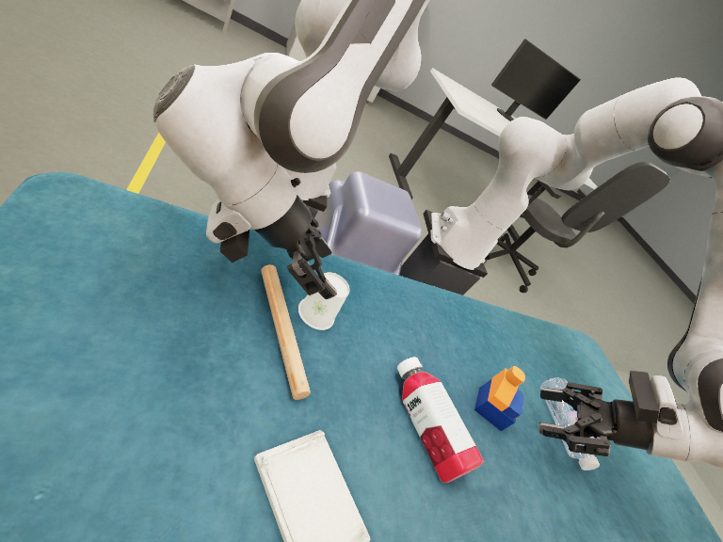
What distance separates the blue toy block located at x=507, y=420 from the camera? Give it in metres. 0.740
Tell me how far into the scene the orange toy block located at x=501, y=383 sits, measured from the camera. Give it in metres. 0.740
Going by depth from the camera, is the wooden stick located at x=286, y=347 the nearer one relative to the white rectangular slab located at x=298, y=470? Nope.
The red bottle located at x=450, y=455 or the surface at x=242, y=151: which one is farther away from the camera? red bottle located at x=450, y=455
